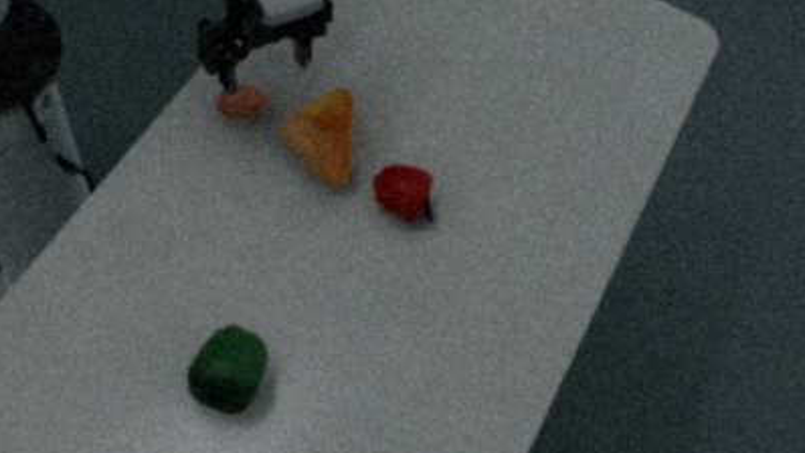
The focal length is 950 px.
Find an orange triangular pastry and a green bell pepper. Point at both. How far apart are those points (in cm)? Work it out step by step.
Orange triangular pastry: at (328, 128), depth ≈ 116.1 cm
Green bell pepper: at (227, 363), depth ≈ 97.9 cm
Gap across the image ≈ 29.0 cm
Depth gap = 116.1 − 97.9 = 18.2 cm
Straight-line distance = √(gap across the image² + depth gap²) = √(29.0² + 18.2²) = 34.2 cm
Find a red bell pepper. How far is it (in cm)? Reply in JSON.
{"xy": [399, 189], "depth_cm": 113.7}
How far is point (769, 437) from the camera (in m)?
2.084
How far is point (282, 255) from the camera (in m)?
1.132
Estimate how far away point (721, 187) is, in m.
2.376
